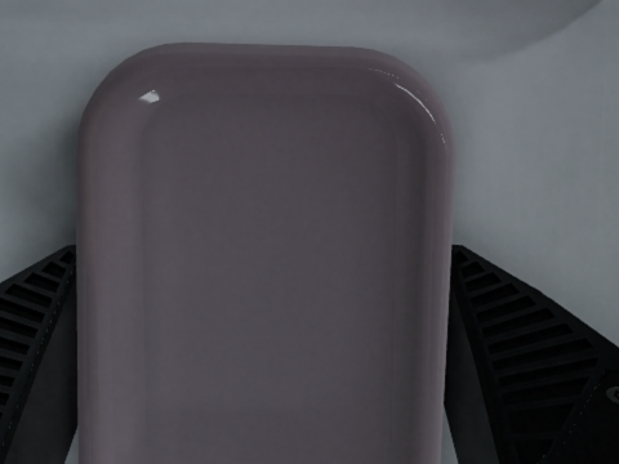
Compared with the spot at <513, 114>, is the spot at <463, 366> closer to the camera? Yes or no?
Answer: yes
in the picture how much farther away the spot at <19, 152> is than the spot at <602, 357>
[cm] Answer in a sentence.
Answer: The spot at <19, 152> is farther from the camera than the spot at <602, 357> by 5.4 centimetres.
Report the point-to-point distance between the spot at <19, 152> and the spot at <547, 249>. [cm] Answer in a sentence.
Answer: Going straight from the spot at <19, 152> to the spot at <547, 249> covers 11.9 centimetres.
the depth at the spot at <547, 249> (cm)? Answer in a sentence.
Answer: The photo places the spot at <547, 249> at a depth of 21.5 centimetres.
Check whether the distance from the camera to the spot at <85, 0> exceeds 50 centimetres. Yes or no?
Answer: no
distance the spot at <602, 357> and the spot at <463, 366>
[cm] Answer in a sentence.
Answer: The vector from the spot at <602, 357> to the spot at <463, 366> has a length of 2.3 centimetres.
